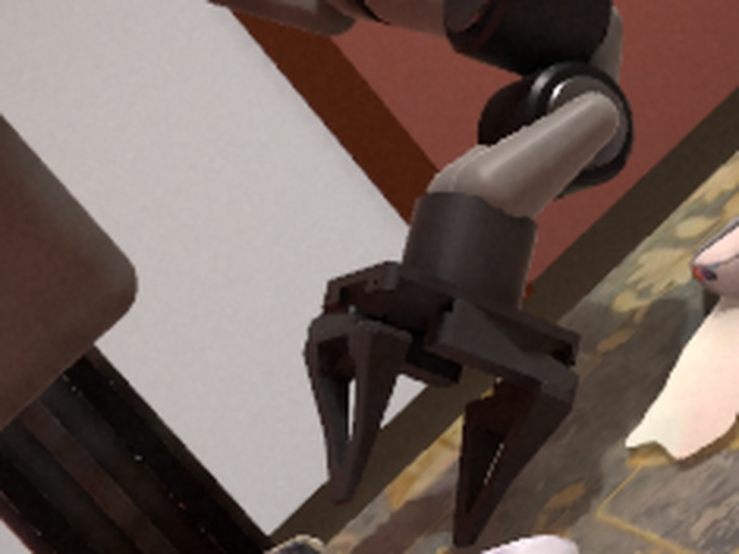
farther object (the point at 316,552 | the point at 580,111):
The point at 580,111
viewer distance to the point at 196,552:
1.73 meters
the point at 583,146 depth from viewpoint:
1.37 meters
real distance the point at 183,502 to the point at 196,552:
0.04 meters
